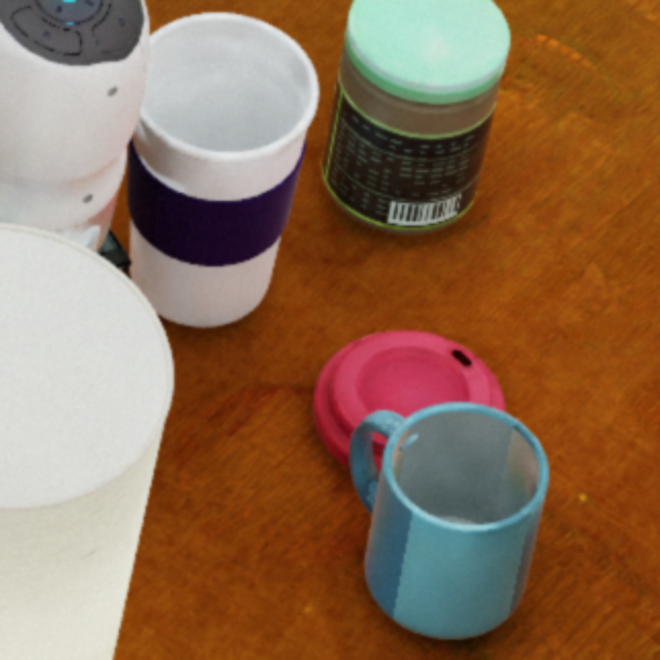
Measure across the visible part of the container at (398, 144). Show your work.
True size ≈ 8.2 cm
Edges: (326, 130), (483, 162)
Apparent size = sqrt((483 - 326)^2 + (162 - 130)^2) = 160 px
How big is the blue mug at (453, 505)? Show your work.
True size ≈ 11.3 cm
Edges: (441, 403), (469, 637)
Apparent size = sqrt((469 - 441)^2 + (637 - 403)^2) = 236 px
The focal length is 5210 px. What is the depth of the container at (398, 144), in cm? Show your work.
Distance from the camera = focal length * true size / apparent size = 5210 * 8.2 / 160 = 267.0 cm
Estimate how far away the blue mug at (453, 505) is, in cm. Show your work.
Distance from the camera = focal length * true size / apparent size = 5210 * 11.3 / 236 = 249.5 cm
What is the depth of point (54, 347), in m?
2.191
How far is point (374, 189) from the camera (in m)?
2.653
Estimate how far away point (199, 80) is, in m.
2.573
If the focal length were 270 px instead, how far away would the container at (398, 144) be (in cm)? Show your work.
Distance from the camera = focal length * true size / apparent size = 270 * 8.2 / 160 = 13.8 cm
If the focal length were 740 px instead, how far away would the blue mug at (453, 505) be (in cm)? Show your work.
Distance from the camera = focal length * true size / apparent size = 740 * 11.3 / 236 = 35.4 cm
